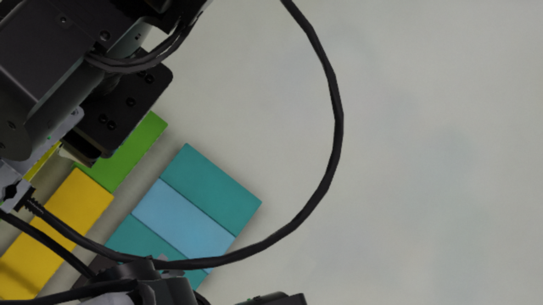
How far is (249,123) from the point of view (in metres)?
1.077

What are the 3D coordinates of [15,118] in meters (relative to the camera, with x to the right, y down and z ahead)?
(-0.121, -0.016, 0.771)

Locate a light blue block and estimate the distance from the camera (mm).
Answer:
[159,207], 1023 mm

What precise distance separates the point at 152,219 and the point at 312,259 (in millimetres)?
112

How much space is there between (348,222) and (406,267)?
1.93 inches

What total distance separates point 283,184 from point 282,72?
0.263 feet

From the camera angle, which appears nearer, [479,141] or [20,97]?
[20,97]

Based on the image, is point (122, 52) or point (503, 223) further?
point (503, 223)

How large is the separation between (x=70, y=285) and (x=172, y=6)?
0.280 meters

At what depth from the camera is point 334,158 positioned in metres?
0.874

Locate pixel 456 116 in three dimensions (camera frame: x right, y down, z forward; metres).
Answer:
(0.128, -0.025, 1.129)

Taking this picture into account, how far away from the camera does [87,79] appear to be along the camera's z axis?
31.52 inches

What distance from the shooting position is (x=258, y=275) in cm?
104.2

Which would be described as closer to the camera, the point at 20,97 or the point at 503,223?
the point at 20,97

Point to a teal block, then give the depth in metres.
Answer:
[207, 192], 1.036 metres

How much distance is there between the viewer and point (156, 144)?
105.1cm

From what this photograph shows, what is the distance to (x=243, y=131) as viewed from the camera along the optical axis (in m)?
1.074

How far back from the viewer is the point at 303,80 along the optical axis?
1101 mm

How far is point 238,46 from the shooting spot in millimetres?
1094
